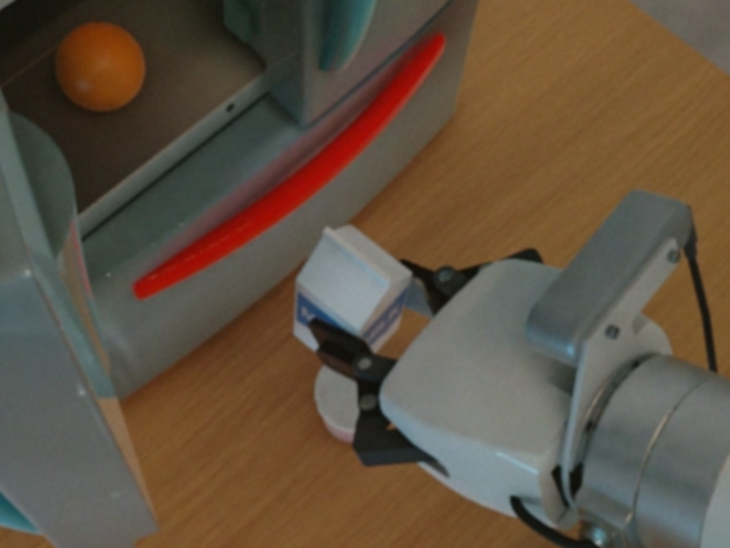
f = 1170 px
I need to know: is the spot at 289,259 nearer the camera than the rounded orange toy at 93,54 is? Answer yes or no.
No.

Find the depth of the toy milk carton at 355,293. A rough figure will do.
About 57 cm.

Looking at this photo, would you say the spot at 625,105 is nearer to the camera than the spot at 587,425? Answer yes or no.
No.

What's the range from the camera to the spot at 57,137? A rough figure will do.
About 68 cm.

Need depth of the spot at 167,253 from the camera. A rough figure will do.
About 69 cm.

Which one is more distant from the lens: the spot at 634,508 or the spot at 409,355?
The spot at 409,355.

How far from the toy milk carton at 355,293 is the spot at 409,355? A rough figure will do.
About 5 cm.

